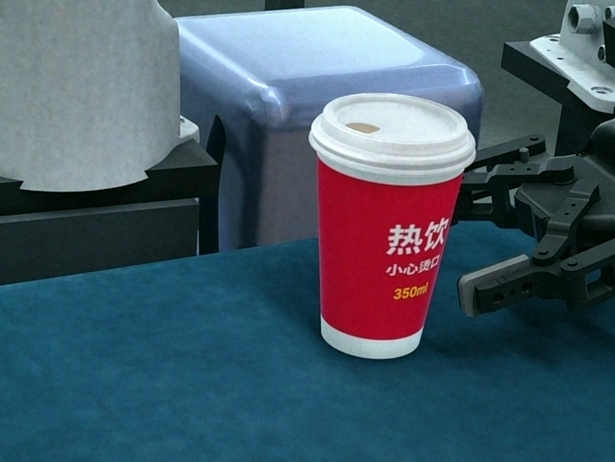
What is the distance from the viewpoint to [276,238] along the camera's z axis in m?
1.08

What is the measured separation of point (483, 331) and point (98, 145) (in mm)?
258

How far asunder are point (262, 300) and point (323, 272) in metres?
0.06

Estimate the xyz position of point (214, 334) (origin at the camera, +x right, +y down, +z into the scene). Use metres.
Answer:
(-0.048, 0.053, 0.772)

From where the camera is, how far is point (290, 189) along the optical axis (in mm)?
1073

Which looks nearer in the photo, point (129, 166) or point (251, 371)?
point (251, 371)

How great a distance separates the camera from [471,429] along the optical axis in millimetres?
707

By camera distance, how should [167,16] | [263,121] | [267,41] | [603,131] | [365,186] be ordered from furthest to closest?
[267,41] > [263,121] > [167,16] > [603,131] > [365,186]

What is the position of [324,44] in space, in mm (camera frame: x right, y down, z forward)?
(13, -142, 1149)

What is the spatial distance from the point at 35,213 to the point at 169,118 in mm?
108

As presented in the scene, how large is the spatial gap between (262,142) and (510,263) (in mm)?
345

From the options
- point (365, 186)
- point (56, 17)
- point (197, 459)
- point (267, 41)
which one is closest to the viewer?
point (197, 459)

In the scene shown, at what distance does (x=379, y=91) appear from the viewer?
1.09m

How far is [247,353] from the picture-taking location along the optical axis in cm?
75.7

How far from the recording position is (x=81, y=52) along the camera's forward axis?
87.0 cm

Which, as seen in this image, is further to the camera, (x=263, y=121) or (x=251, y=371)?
(x=263, y=121)

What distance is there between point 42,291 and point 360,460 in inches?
8.60

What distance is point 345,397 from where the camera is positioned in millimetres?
725

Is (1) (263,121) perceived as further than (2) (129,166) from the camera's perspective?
Yes

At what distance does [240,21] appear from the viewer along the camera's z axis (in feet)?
3.89

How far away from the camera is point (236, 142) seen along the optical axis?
1.07 m

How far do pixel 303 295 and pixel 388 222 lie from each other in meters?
0.12

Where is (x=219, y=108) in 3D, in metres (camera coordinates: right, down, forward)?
(-0.063, -0.088, 1.083)
